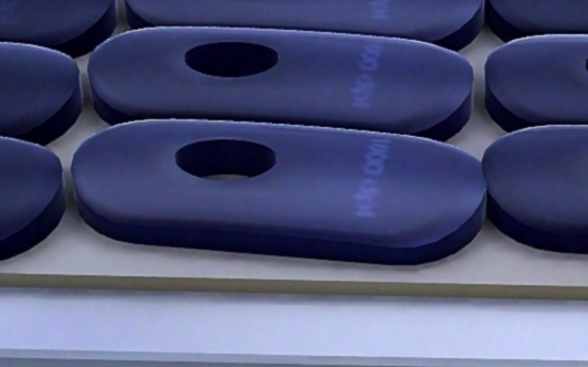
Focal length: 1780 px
The camera is separated from the point at (518, 150) by 240 millimetres.
The distance separating the point at (199, 70) and the point at (340, 304) is roughly 51 millimetres.
The distance between the lens and the point at (451, 264) is 232 millimetres.
As far as I can tell, the point at (201, 121) is 251 millimetres from the camera.
The point at (371, 222) is at a depth of 232 millimetres.
As far as I can tell, the point at (340, 304) is 232 millimetres from the camera.
